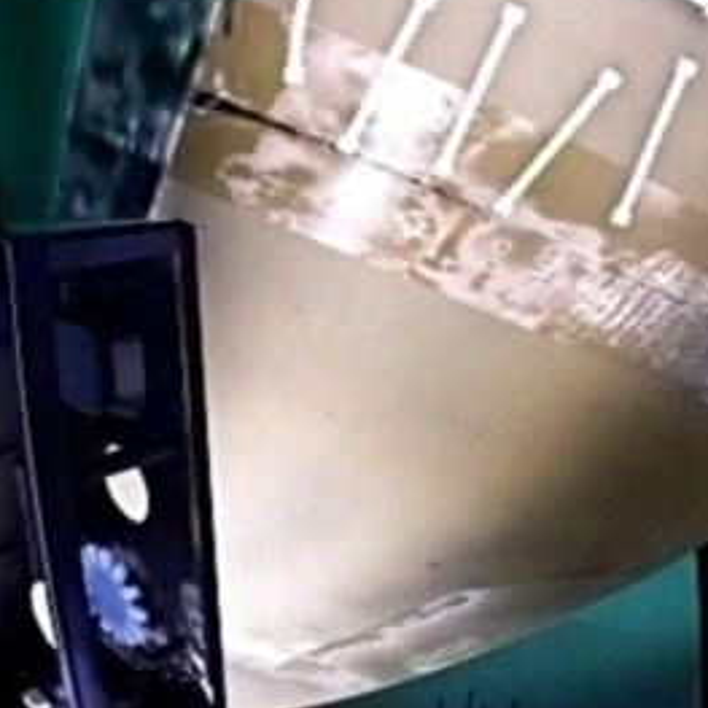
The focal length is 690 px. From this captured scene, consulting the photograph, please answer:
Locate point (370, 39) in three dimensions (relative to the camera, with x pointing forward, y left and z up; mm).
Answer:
(214, -8, 105)

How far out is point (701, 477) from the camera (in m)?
0.381

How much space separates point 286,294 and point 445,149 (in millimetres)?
108

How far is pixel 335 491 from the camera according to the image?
44.2 centimetres

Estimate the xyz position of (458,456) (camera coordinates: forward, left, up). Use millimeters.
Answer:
(390, -60, -59)

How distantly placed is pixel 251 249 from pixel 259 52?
0.095 m

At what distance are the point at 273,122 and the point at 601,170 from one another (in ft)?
0.414

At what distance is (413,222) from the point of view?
27.1 cm

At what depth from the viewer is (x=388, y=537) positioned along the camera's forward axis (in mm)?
480

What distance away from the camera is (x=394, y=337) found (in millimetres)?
324

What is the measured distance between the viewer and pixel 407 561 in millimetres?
507

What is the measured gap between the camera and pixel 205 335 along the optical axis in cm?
34.6

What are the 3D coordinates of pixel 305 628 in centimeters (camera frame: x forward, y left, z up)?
(67.4, 3.8, -28.4)

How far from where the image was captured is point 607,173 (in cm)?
24.1

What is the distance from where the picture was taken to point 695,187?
240mm
